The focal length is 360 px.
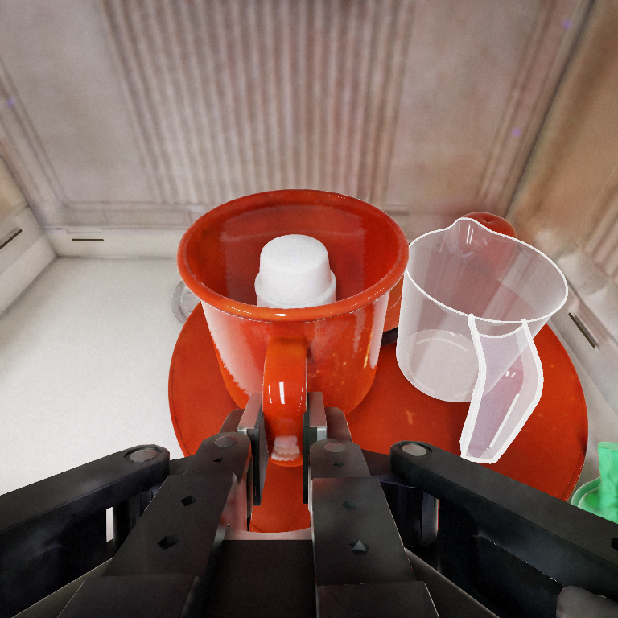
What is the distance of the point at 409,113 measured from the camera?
287 millimetres

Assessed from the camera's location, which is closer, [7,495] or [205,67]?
[7,495]

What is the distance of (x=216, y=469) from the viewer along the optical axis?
76mm

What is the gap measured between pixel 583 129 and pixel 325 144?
0.605 feet

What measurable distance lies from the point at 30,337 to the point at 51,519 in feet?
0.965

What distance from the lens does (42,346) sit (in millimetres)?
285

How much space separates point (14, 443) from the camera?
226 mm

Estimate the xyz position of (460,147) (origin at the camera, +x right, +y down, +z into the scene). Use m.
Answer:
(0.127, -0.135, 0.303)

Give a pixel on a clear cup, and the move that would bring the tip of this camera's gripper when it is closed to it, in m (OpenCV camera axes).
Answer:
(475, 301), offset (0.122, -0.044, 0.117)

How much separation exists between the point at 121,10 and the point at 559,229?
348 millimetres

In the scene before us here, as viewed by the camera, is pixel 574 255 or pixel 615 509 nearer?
pixel 615 509

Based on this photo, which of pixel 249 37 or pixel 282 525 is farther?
pixel 249 37

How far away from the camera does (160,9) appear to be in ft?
0.808

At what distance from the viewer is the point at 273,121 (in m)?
0.291

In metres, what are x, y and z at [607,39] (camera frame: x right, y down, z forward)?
(0.189, -0.170, 0.230)

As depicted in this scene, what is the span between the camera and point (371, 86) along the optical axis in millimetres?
274

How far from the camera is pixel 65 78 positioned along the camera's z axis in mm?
275

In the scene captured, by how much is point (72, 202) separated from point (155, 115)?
0.126 metres
